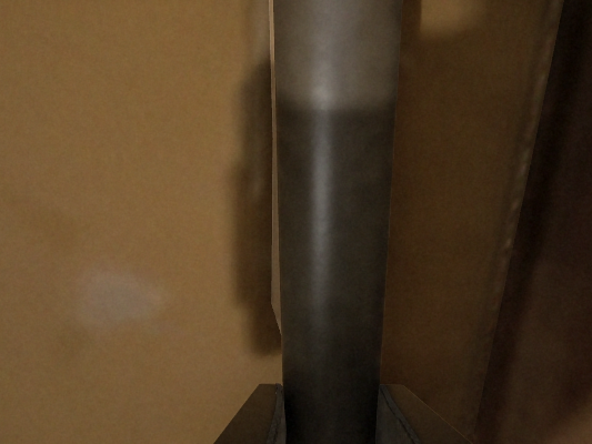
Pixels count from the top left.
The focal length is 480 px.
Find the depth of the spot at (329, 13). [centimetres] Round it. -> Seen from the camera, the spot at (329, 13) lies at a depth of 7 centimeters.
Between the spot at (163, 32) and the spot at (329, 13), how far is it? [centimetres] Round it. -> The actual distance between the spot at (329, 13) and the spot at (163, 32) is close to 4 centimeters.
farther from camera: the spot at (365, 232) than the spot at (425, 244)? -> No
